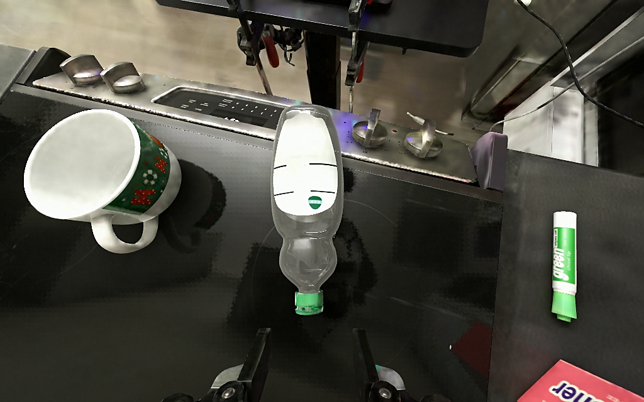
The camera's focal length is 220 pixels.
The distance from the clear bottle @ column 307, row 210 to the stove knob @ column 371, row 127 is 14.6 cm.
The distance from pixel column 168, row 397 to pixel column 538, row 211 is 38.9 cm.
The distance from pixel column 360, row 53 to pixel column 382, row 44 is 140.5 cm.
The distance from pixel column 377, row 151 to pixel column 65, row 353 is 46.6 cm.
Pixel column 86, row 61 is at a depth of 36.8 cm.
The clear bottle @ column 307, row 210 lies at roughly 22.7 cm from the camera.
